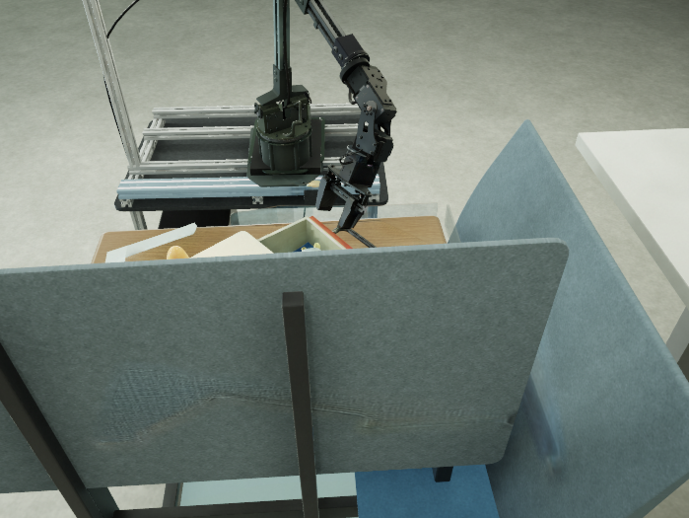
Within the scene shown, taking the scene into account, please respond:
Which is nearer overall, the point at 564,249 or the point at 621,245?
the point at 564,249

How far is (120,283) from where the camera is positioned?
555mm

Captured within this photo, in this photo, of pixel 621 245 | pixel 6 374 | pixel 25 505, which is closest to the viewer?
pixel 6 374

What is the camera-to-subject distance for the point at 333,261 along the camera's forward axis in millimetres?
556

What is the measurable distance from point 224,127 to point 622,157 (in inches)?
30.98

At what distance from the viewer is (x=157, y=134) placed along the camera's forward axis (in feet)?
4.14

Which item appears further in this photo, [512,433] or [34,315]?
[512,433]

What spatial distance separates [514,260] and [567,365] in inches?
10.46

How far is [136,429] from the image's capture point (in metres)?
0.71

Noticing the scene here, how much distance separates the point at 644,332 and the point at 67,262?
1794 millimetres

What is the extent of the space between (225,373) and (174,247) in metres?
0.20

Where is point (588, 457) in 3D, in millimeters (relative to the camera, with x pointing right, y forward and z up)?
(283, 700, -230)

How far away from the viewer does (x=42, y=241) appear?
203.8cm

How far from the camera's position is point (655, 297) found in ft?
6.00

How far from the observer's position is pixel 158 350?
2.039ft

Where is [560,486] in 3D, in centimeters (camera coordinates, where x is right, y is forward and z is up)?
(26.4, 73.7, -27.8)

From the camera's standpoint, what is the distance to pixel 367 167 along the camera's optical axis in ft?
2.75

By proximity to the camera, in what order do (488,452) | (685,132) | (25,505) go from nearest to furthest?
(488,452), (685,132), (25,505)

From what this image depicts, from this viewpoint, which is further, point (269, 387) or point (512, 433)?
point (512, 433)

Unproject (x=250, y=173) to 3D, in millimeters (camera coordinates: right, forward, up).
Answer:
(-177, 1126, 162)

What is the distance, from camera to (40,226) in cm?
209.9

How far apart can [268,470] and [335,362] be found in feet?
0.78

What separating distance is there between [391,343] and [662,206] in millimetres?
597
